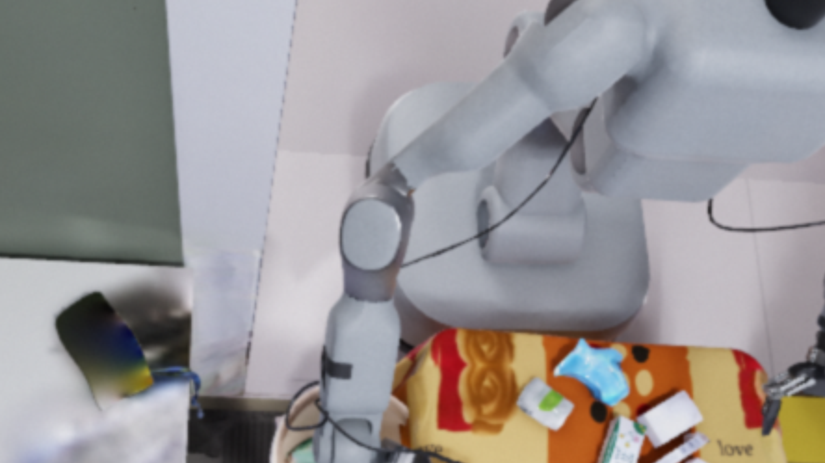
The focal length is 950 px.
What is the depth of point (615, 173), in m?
1.346
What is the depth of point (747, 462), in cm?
162.0
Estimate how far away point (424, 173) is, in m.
1.234
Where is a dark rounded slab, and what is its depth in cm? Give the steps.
Location: (110, 378)
Edge pixels: (77, 301), (131, 397)
Size in pixels = √((131 - 77)² + (397 - 301)²) = 110 px
Physical size ≈ 15.5 cm
Distance = focal length × physical size / size in pixels = 950 × 15.5 / 110 = 133.9 cm
